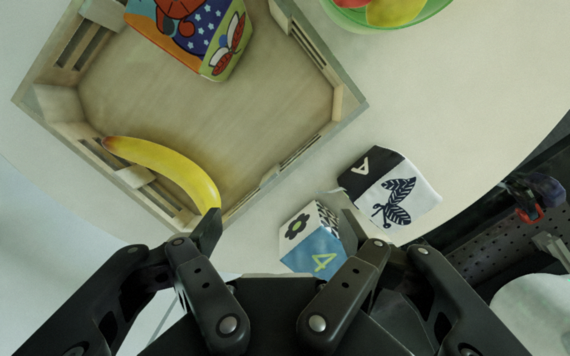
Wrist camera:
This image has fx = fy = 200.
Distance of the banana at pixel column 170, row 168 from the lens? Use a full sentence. The estimated depth of the banana at pixel column 170, row 168 from the camera is 26.6 cm.
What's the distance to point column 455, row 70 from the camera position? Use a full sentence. Looking through the camera, point column 455, row 70 is about 26.2 cm away.
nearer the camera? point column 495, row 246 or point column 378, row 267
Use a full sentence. Of point column 378, row 267 and point column 495, row 246, the one nearer the lens is point column 378, row 267.
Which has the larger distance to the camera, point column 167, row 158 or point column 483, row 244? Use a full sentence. When point column 167, row 158 and point column 483, row 244 are compared by camera distance, the farther is point column 483, row 244.
